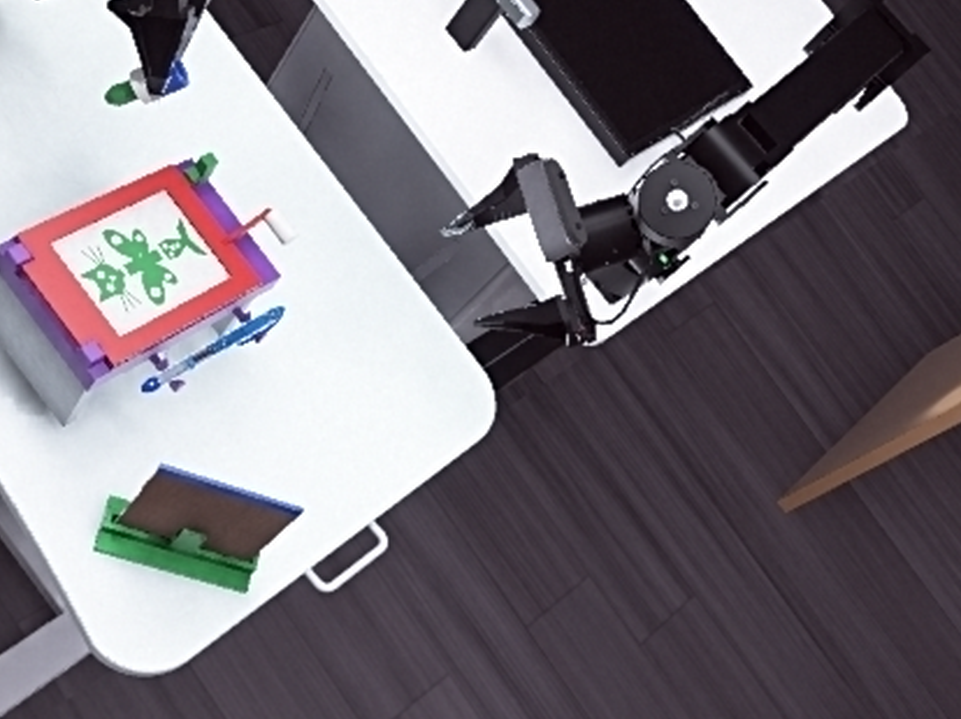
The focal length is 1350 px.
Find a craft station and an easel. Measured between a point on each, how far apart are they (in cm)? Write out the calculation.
Craft station: pixel (33, 328), depth ≈ 108.2 cm
Easel: pixel (138, 546), depth ≈ 110.9 cm
Difference in the image plane ≈ 19.6 cm
Depth difference = 110.9 − 108.2 = 2.7 cm
Straight-line distance = √(difference in the image plane² + depth difference²) = √(19.6² + 2.7²) = 19.8 cm
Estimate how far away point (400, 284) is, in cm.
137.2
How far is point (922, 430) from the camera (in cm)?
212.2
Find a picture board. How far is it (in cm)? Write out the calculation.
Position in the image: (263, 518)
Edge pixels: (137, 492), (275, 535)
Size in the image = √((275 − 137)² + (535 − 492)²) = 145 px
Physical size ≈ 11.6 cm
Distance = focal length × physical size / size in the image = 1350 × 11.6 / 145 = 108.0 cm
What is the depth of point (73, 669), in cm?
168.5
